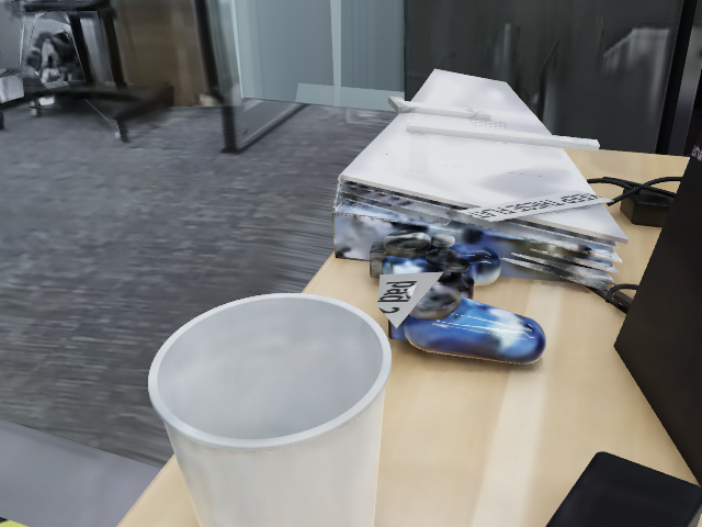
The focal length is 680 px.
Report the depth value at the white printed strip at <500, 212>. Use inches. 20.9 inches
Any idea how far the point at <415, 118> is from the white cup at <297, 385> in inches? 15.9 inches
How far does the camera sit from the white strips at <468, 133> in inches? 25.3 inches
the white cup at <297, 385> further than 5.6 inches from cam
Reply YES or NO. YES
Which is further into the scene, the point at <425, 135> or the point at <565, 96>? The point at <565, 96>
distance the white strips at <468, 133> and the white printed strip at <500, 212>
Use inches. 5.5 inches
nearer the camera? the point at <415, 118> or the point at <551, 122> The point at <415, 118>
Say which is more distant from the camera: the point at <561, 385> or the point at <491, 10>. The point at <491, 10>
